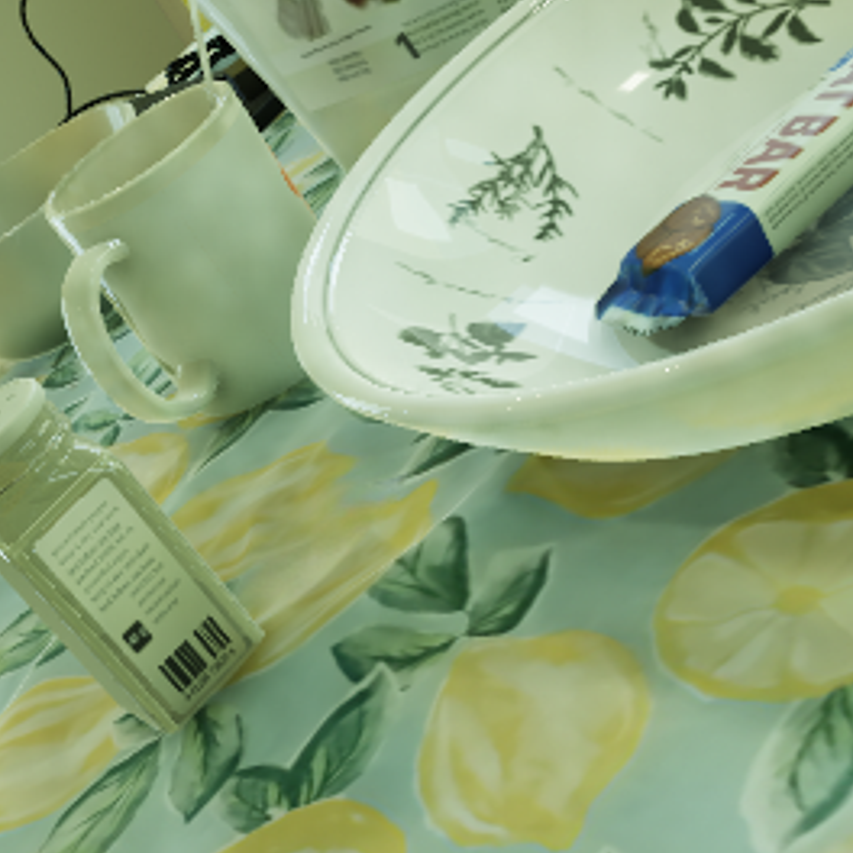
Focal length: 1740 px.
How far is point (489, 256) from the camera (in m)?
0.562
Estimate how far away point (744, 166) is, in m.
0.506
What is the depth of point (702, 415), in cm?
37.9
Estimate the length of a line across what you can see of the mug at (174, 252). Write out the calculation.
Actual size ≈ 12.4 cm
Edge pixels: (102, 142), (271, 399)
Size in the image = sqrt((271 - 102)^2 + (399 - 142)^2) = 308 px
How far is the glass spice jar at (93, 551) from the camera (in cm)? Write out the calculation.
Actual size ≈ 4.8 cm
Edge pixels: (32, 607), (153, 497)
Size in the image = sqrt((153 - 32)^2 + (607 - 497)^2) = 164 px
Depth = focal length * actual size / size in the image = 1740 * 4.8 / 164 = 50.9 cm
